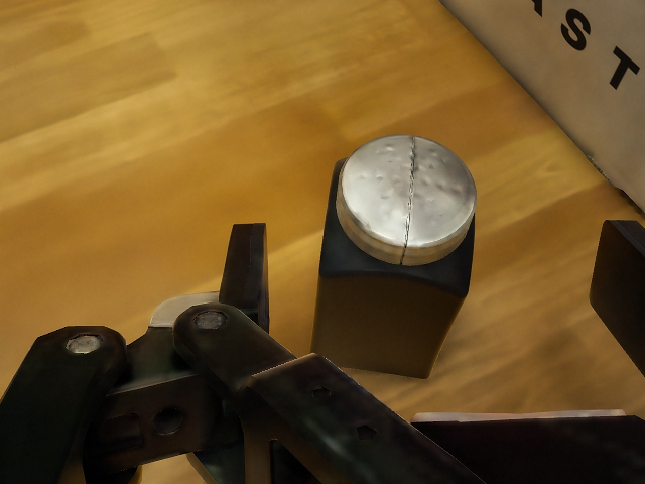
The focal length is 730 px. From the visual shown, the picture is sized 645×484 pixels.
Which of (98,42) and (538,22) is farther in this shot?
(98,42)

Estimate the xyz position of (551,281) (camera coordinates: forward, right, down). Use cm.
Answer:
(22.5, 7.1, 1.2)

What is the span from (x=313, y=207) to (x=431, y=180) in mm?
82

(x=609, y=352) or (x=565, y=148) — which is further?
(x=565, y=148)

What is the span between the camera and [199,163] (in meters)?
0.24

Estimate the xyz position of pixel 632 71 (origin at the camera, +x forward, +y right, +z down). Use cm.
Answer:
(21.6, 9.2, -5.1)

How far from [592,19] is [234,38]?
127 millimetres

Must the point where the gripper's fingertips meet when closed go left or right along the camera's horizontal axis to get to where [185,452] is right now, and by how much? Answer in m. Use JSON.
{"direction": "left", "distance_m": 0.046}

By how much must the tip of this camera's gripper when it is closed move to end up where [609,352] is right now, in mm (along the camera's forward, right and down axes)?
(44, 60, 32)

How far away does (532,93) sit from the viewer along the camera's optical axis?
10.36 inches

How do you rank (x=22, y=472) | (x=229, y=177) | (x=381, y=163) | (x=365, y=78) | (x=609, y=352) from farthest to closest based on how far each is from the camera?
(x=365, y=78)
(x=229, y=177)
(x=609, y=352)
(x=381, y=163)
(x=22, y=472)

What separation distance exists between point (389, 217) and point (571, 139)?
12.8 cm

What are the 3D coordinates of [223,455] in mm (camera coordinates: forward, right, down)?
(119, -16, 35)

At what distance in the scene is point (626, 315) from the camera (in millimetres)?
148

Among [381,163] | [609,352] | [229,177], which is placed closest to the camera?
[381,163]

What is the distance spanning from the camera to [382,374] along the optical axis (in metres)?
0.21

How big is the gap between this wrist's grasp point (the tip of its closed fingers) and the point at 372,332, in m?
0.03

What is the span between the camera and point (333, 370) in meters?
0.10

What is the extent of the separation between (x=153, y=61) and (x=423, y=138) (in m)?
0.14

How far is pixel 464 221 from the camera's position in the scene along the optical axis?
0.512 feet

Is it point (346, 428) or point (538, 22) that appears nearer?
point (346, 428)

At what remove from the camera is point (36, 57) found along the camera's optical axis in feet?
0.87

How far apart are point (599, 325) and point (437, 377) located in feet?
0.17

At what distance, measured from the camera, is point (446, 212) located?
156mm

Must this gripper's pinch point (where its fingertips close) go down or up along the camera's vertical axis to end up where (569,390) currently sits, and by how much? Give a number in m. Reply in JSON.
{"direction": "down", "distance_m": 0.042}

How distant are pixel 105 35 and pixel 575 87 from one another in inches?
6.71

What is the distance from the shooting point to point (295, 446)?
3.44 inches
